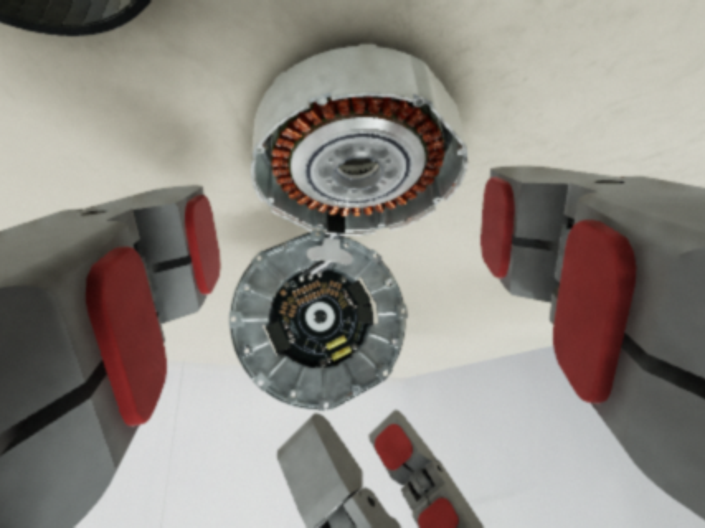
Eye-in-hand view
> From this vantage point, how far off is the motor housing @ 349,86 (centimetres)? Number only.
13
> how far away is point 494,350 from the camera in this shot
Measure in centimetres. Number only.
68
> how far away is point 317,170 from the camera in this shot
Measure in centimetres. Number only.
17
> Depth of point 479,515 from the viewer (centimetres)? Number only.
92
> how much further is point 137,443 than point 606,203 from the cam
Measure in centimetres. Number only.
48
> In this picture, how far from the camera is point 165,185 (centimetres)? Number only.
21
